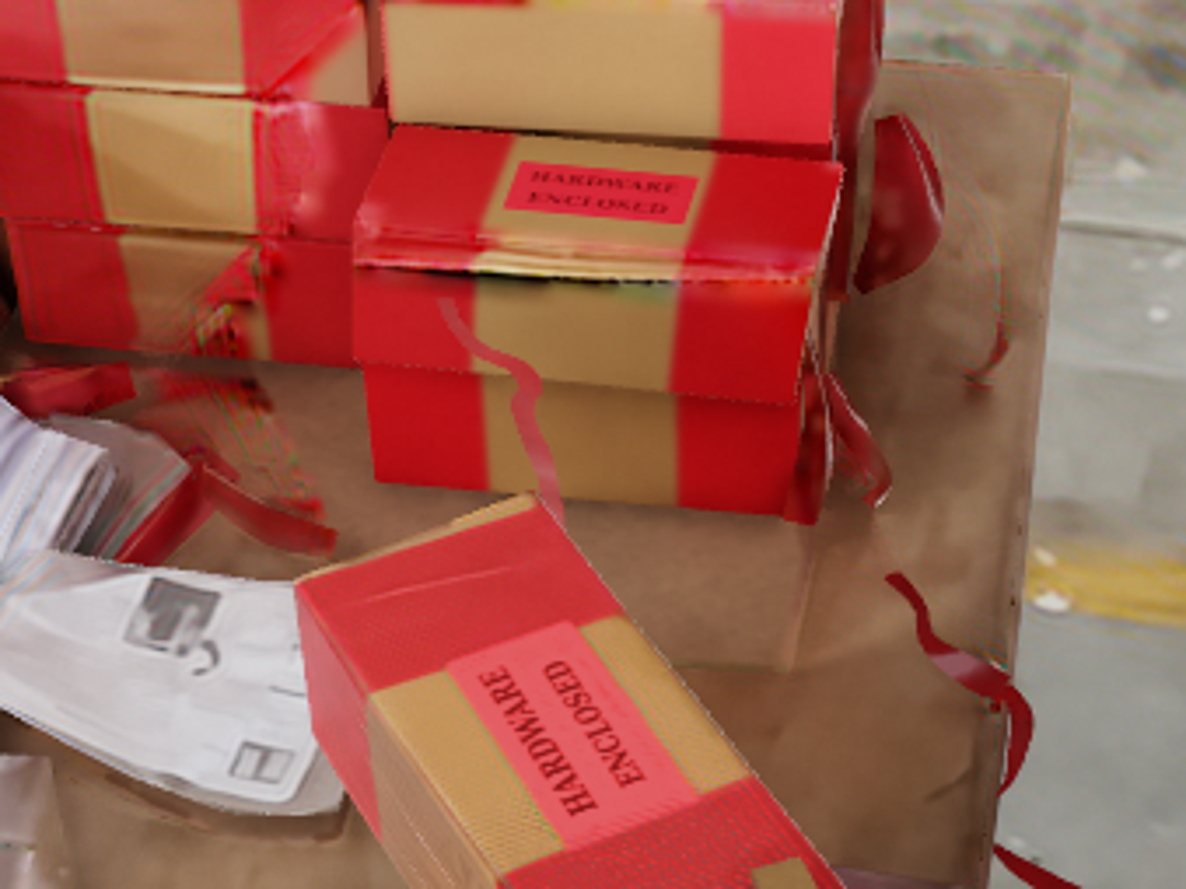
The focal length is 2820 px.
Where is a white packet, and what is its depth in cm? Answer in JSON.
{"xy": [152, 708], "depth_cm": 110.7}
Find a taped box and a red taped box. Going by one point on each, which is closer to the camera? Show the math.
Taped box: pixel (579, 225), depth ≈ 114.0 cm
Red taped box: pixel (446, 712), depth ≈ 75.6 cm
Comparison: 75.6 < 114.0
Closer to the camera: red taped box
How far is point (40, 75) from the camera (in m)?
1.230
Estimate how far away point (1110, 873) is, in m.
2.137
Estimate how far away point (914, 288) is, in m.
1.344
